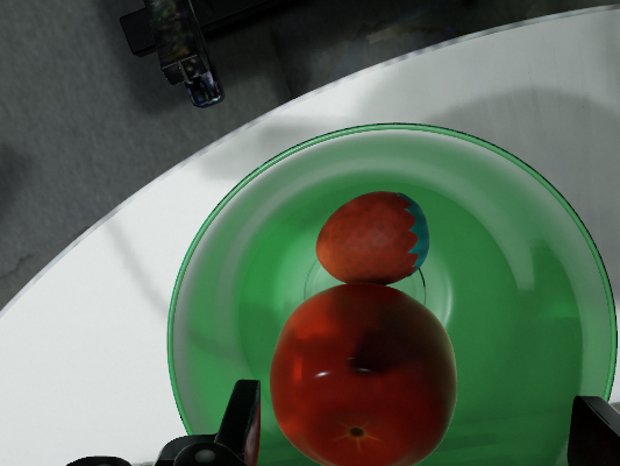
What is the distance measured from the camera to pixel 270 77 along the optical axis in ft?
3.195

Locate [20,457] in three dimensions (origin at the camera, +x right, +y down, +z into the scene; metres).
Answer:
(-0.149, 0.115, 0.283)

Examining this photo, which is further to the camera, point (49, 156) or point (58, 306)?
point (49, 156)

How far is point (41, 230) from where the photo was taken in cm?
101.1

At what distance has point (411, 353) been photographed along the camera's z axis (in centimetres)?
19.8

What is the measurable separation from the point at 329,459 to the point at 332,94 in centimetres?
15.7

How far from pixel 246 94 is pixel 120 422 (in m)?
0.775

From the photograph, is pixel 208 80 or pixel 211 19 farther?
pixel 211 19

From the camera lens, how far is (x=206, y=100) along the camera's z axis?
286 millimetres

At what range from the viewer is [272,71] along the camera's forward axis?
3.191 feet

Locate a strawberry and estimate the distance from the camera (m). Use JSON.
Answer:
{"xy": [389, 235], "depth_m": 0.222}

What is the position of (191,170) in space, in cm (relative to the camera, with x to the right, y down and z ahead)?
(-5.6, -3.0, 26.4)

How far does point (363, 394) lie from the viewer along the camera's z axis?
19.3 centimetres

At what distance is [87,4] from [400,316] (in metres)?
0.964

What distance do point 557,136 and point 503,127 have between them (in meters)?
0.026

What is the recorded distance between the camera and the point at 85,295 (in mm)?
272

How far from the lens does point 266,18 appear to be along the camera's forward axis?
0.962 meters

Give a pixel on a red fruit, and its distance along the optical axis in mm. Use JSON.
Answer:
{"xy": [376, 389], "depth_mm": 193}

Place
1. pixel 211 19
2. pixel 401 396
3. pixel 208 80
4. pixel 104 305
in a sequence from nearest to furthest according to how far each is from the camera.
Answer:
pixel 401 396 < pixel 104 305 < pixel 208 80 < pixel 211 19
